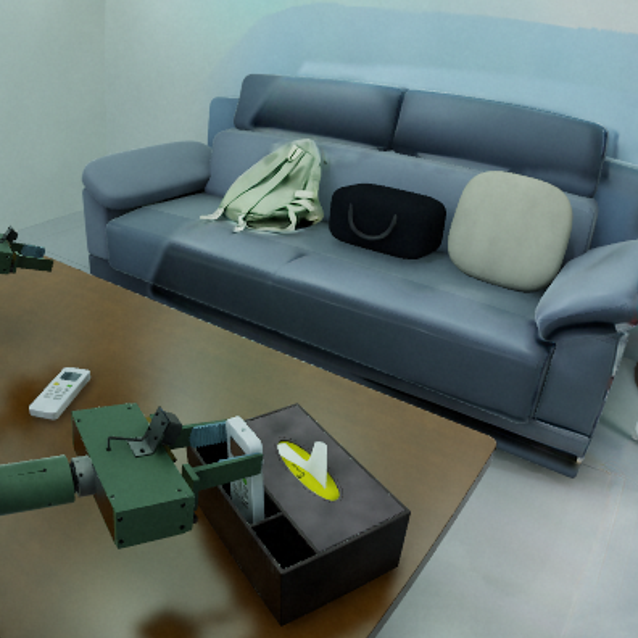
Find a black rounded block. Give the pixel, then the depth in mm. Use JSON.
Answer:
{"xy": [424, 219], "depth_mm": 1654}

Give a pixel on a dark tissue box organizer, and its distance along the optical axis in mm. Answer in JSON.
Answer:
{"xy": [347, 535], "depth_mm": 537}

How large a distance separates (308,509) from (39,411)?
0.505m

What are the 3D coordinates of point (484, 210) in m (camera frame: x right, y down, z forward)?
(0.487, -0.326, 1.599)

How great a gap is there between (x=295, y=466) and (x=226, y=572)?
0.150 meters

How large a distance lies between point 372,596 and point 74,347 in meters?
0.746

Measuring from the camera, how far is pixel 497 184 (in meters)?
1.593

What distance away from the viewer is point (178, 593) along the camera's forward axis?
0.561 metres

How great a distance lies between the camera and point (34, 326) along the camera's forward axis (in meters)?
1.091

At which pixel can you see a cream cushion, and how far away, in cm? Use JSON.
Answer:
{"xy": [505, 219], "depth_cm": 156.5}

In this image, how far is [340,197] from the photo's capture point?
1.774 m

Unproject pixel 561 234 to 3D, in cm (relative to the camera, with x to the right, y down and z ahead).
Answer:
(69.2, -25.0, 150.0)

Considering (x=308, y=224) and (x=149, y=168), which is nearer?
(x=308, y=224)

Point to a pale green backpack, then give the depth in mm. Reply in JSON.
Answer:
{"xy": [287, 174], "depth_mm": 1970}

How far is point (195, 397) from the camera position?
2.970 ft

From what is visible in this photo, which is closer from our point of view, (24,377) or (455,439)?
(455,439)

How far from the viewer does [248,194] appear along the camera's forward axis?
1952mm

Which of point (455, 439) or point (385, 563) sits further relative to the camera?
point (455, 439)

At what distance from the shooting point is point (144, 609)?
53.6cm

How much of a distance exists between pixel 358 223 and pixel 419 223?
0.206 m

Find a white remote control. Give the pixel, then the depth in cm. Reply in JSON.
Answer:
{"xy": [60, 385], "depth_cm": 87.9}

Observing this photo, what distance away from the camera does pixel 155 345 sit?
3.437ft
